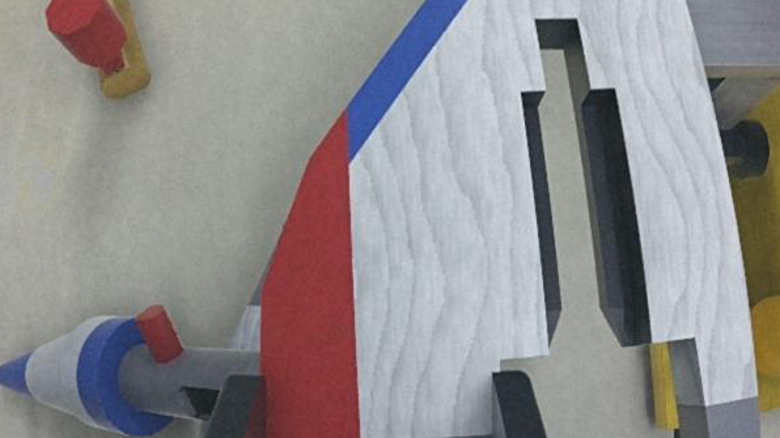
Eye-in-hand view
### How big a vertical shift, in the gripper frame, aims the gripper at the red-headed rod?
0.057 m up

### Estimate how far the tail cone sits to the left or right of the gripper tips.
0.055 m left

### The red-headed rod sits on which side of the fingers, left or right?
left

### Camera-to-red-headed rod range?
~0.186 m

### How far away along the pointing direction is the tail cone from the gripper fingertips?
~0.042 m

